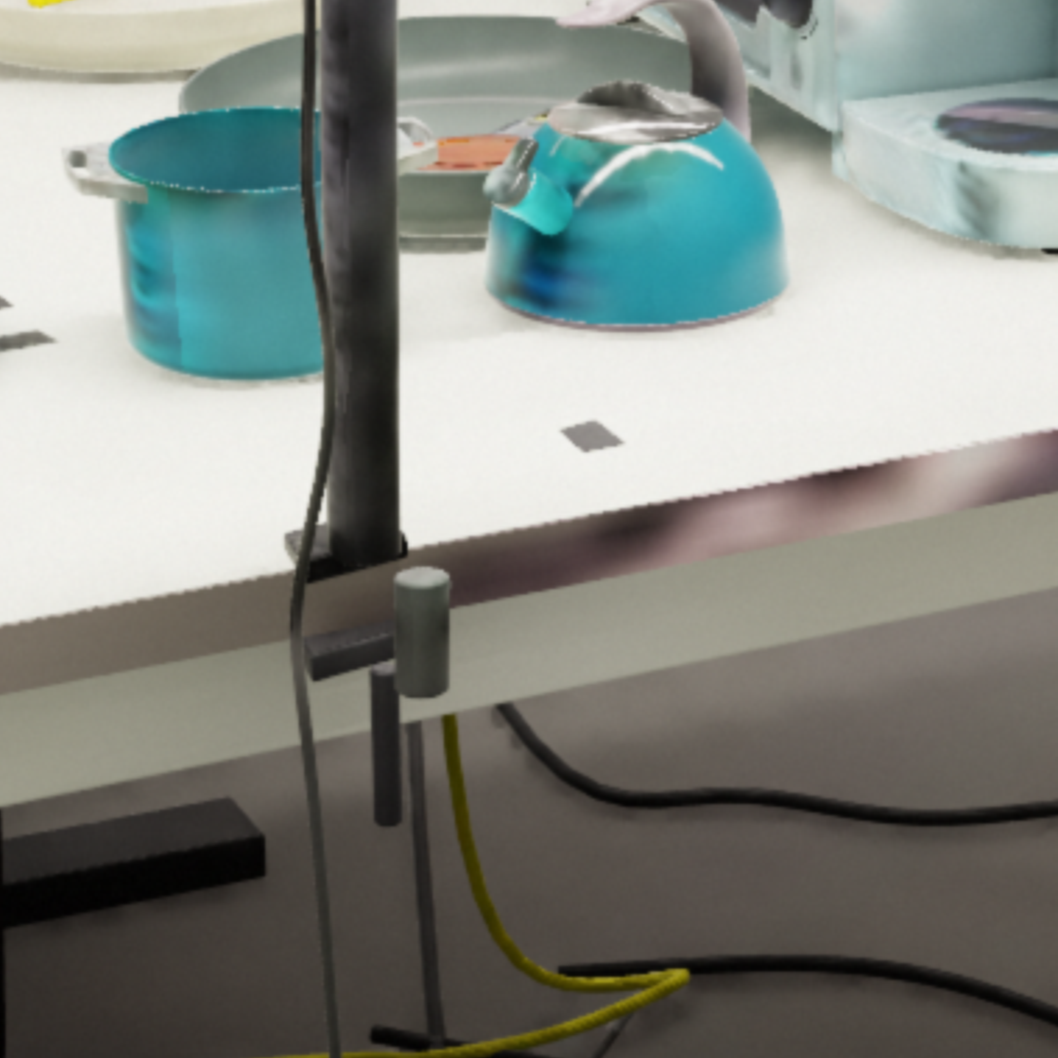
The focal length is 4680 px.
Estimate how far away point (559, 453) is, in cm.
175.5
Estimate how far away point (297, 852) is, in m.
3.224
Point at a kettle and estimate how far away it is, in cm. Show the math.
Position in the image: (595, 110)
Opposite edges: (550, 113), (723, 113)
Span in pixels = 723 - 550 = 173 px
Actual span ≈ 7.0 cm
Depth = focal length · actual span / span in pixels = 4680 · 7.0 / 173 = 189.4 cm
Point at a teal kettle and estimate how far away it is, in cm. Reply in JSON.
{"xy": [595, 261], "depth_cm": 186.9}
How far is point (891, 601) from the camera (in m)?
1.795
